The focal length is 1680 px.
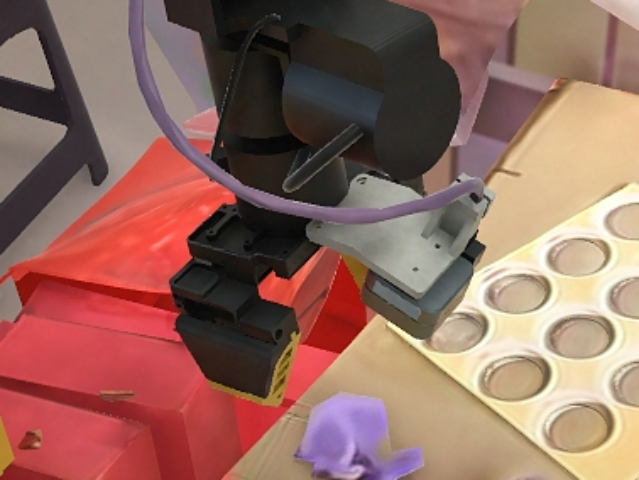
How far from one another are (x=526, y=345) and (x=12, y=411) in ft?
1.016

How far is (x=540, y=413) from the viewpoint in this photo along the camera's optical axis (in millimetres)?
977

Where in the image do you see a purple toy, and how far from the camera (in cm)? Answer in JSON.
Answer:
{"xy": [333, 431], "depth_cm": 95.2}

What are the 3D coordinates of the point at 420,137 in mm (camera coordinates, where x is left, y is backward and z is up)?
(-44, -744, 45)

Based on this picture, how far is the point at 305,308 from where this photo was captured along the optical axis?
1076 mm

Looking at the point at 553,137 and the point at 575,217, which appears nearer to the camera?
the point at 575,217

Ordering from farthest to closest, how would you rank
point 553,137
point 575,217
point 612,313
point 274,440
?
point 553,137 > point 575,217 > point 612,313 > point 274,440

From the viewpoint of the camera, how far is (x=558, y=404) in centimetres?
98.1

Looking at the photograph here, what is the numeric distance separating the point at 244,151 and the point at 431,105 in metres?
0.108

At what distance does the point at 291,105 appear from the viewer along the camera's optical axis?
75.4 cm

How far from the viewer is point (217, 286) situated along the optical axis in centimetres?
82.9

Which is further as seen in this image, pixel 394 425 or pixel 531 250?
pixel 531 250

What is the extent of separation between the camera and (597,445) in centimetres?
95.8

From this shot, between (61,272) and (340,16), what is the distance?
1.900 ft

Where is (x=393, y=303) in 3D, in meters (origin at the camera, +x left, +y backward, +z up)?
(-0.035, -0.803, -0.030)

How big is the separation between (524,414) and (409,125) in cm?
29.5

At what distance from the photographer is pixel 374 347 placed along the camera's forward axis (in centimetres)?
103.3

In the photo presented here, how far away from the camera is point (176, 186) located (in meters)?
1.367
